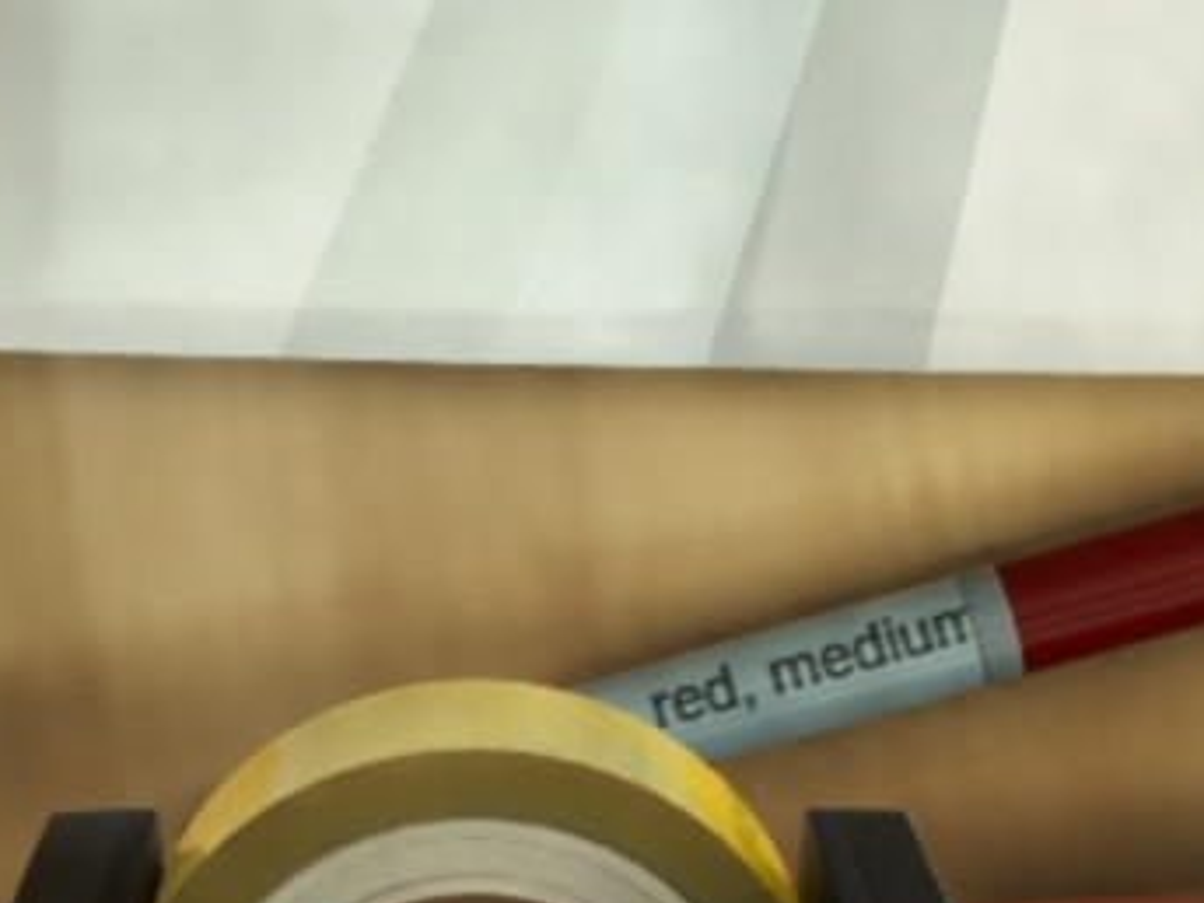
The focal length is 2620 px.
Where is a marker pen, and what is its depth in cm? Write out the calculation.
Position in the image: (761, 673)
Opposite edges: (780, 627), (812, 734)
Size in the image = sqrt((812 - 780)^2 + (734 - 627)^2) = 112 px
Physical size: about 1.1 cm
Depth = focal length * physical size / size in the image = 2620 * 1.1 / 112 = 25.7 cm
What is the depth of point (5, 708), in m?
0.28
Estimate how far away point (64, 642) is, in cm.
27.6
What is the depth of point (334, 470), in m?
0.27
